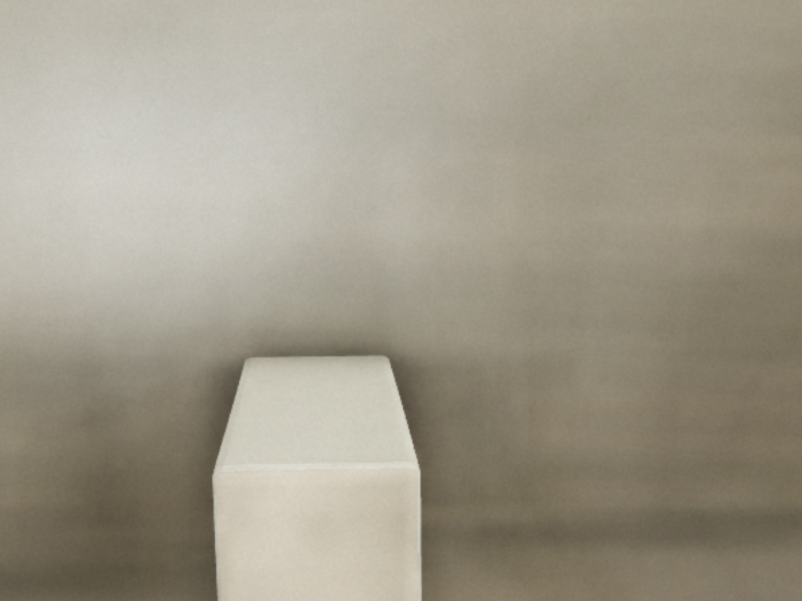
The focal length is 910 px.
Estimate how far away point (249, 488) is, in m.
0.062
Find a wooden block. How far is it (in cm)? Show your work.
Location: (288, 564)
Edges: (216, 567), (420, 565)
Size in pixels = sqrt((420 - 216)^2 + (567 - 565)^2) = 204 px
True size ≈ 1.4 cm
Depth = focal length * true size / size in pixels = 910 * 1.4 / 204 = 6.2 cm
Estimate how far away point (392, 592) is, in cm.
6.4
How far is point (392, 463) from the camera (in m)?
0.063
